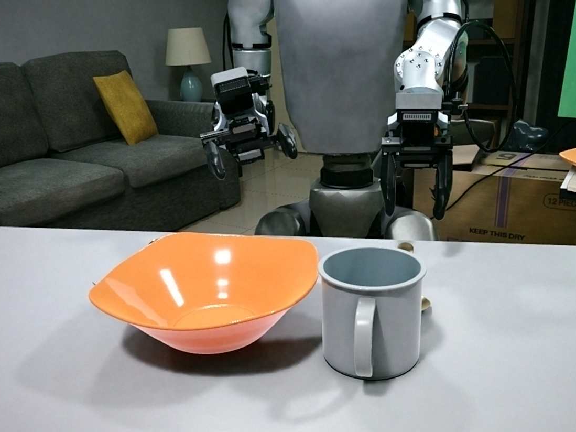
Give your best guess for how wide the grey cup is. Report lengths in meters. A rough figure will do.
0.08 m.
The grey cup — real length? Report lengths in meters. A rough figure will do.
0.12 m.
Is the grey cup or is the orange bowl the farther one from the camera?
The orange bowl.
